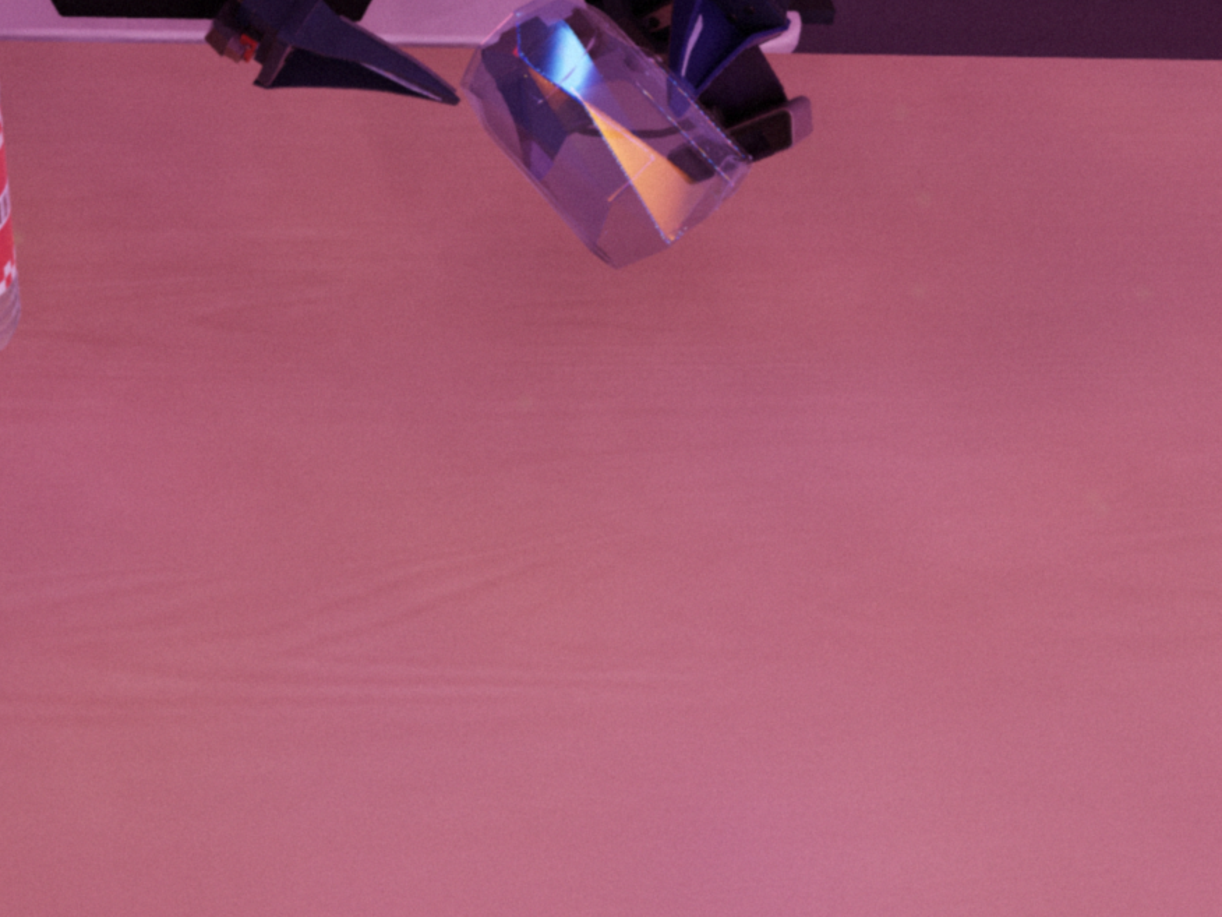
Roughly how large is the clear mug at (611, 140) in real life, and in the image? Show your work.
Physical size ~ 12.1 cm
Endpoints: (502, 22), (692, 227)
Size in pixels = sqrt((692 - 502)**2 + (227 - 22)**2) = 280 px
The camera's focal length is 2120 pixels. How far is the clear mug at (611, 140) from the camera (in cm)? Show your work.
Depth = focal length * physical size / size in pixels = 2120 * 12.1 / 280 = 91.6 cm
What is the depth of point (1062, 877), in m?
0.837
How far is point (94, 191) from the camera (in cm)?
105.4
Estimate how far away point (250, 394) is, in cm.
96.5
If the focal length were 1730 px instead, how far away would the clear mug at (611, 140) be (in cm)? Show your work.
Depth = focal length * physical size / size in pixels = 1730 * 12.1 / 280 = 74.8 cm
